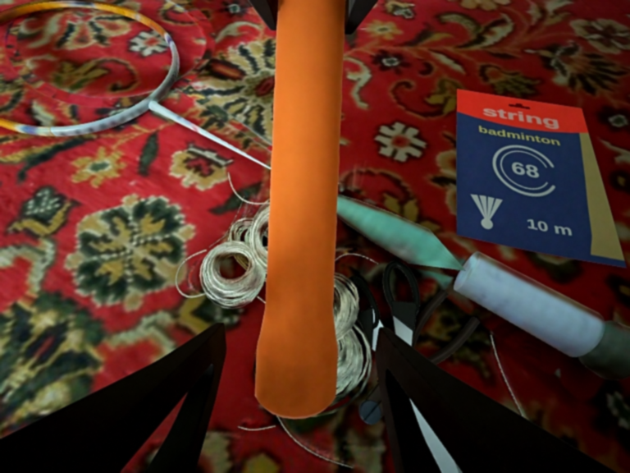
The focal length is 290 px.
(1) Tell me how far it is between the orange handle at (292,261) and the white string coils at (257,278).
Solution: That's roughly 10.8 centimetres.
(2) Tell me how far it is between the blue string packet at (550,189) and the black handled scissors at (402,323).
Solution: That's roughly 18.7 centimetres.
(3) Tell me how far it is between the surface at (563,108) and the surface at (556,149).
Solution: That's roughly 6.5 centimetres.
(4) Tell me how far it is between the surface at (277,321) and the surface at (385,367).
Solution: That's roughly 4.0 centimetres.
